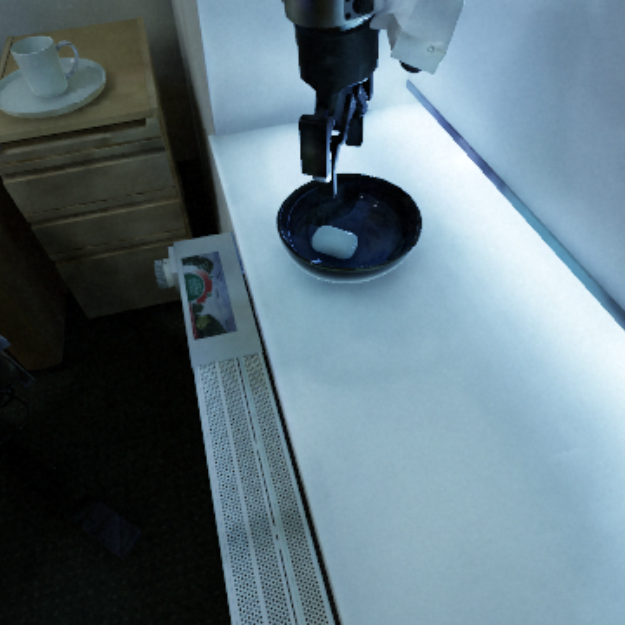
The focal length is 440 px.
The real width of the white mug at (33, 66) is about 0.13 meters.
Of the two, the white mug at (33, 66) and the dark blue bowl at (391, 226), the farther is the white mug.
